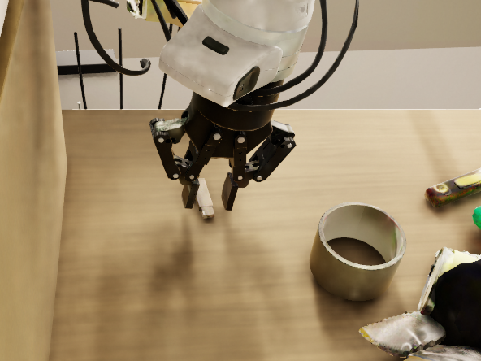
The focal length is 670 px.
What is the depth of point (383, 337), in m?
0.592
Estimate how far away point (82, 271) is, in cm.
61.9
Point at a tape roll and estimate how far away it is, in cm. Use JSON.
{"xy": [381, 232], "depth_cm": 67.5}
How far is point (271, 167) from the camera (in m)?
0.654
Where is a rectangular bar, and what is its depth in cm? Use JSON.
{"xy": [453, 186], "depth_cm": 75.6}
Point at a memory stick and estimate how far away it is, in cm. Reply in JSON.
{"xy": [207, 208], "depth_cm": 68.8}
